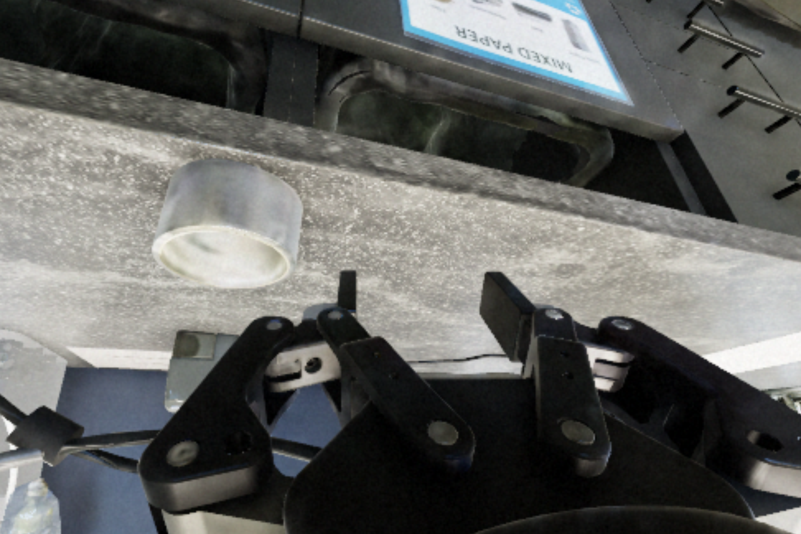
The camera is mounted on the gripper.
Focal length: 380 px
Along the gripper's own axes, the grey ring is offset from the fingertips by 104 millimetres to the left, 25 millimetres up and 64 millimetres forward.
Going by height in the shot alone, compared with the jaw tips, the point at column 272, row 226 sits higher.
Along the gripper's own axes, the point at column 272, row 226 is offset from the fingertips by 78 millimetres to the left, 9 millimetres up and 68 millimetres forward.
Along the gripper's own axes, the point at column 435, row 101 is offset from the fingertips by 65 millimetres to the right, 84 millimetres up and 308 millimetres forward.
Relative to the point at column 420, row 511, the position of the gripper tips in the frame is higher.
